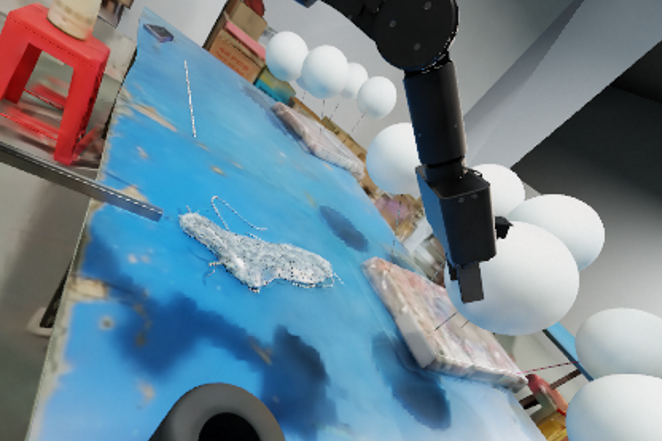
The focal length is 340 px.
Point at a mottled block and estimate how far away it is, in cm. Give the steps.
Location: (473, 357)
Edge pixels: (362, 262), (491, 383)
Apparent size = √((491 − 362)² + (383 − 262)²) = 177 px
Real size ≈ 48.0 cm
Depth = focal length × real size ÷ apparent size = 340 × 48.0 ÷ 177 = 92.2 cm
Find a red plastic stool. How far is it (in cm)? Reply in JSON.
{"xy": [24, 24], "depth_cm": 123.8}
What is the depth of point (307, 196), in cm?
114.0
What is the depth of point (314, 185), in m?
1.28
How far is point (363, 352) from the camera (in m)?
0.68
